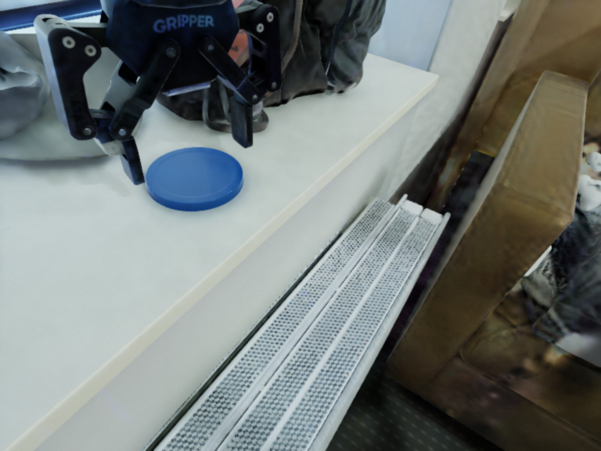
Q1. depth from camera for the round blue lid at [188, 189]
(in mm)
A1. 275 mm

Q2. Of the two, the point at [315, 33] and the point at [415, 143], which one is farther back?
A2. The point at [415, 143]

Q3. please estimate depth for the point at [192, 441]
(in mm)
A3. 309 mm

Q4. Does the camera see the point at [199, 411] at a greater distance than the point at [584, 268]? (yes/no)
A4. No

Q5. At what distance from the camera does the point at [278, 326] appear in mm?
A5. 397 mm

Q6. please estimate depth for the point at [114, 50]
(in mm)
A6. 194 mm

